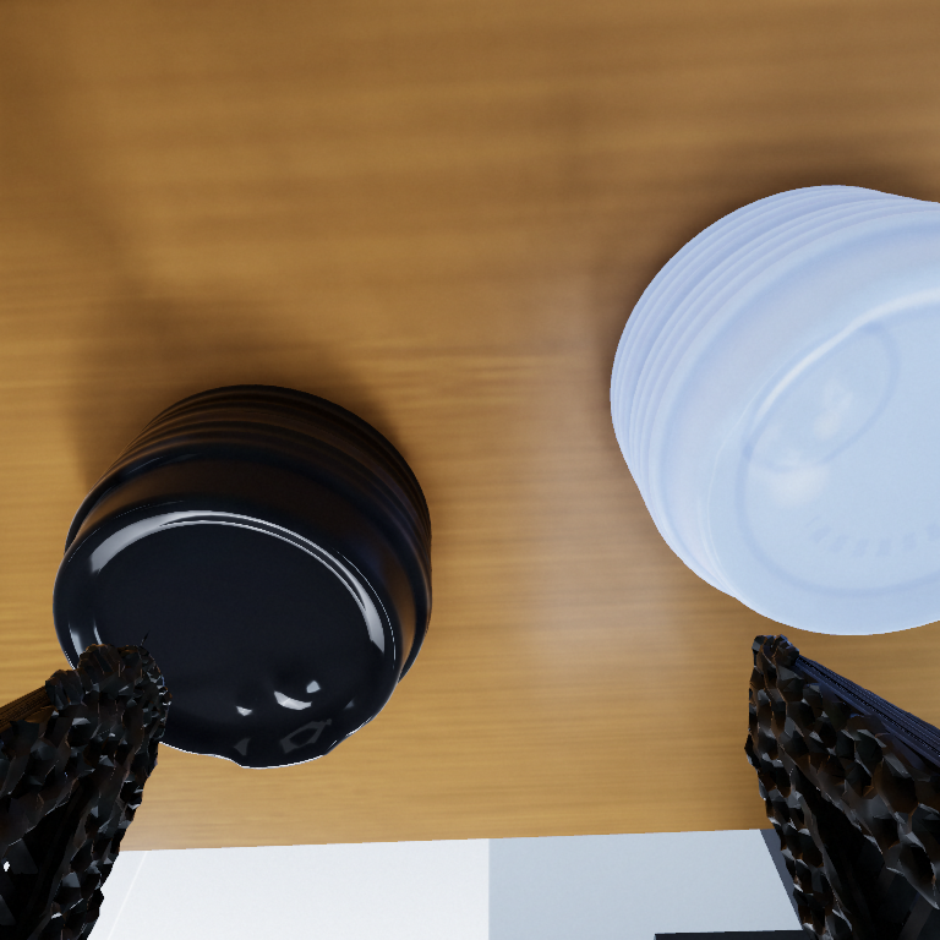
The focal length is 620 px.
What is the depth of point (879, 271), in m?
0.091
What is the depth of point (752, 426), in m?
0.100
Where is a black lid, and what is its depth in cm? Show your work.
Location: (256, 589)
Endpoints: (88, 492), (390, 697)
Size in the image = √((390 − 88)² + (697 − 492)²) = 365 px
True size ≈ 7.5 cm
Distance = focal length × true size / size in the image = 620 × 7.5 / 365 = 12.7 cm
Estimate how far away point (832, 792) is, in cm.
7.2
